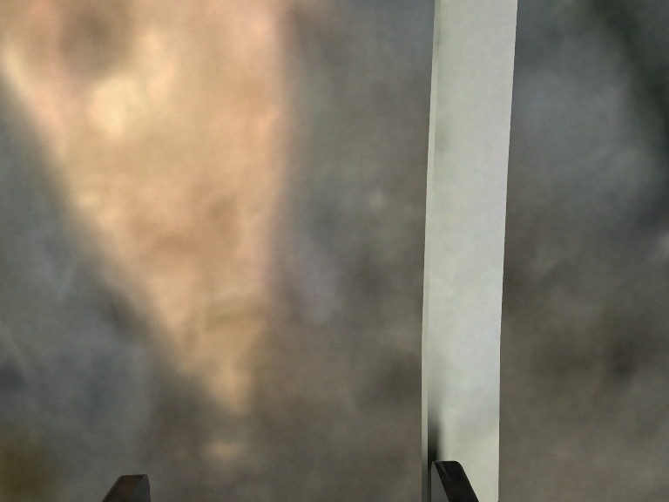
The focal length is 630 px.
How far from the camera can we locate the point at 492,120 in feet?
0.719

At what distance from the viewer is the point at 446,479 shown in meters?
0.137

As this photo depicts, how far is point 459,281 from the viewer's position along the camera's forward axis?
0.728ft

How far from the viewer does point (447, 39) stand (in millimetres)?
213

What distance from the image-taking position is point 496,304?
22.7 cm

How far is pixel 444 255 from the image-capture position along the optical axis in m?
0.220

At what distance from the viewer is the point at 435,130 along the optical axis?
21.6 centimetres

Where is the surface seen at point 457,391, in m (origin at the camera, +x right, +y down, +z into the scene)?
(0.044, 0.051, 0.226)

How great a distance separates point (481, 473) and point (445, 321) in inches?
2.36

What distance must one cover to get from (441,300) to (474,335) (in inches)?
0.73

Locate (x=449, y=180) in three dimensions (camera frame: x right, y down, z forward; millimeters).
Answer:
(40, -24, 218)

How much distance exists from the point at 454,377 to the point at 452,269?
3.9 centimetres

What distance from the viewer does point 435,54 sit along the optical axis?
0.215 metres

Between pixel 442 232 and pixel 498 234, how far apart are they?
0.072 feet
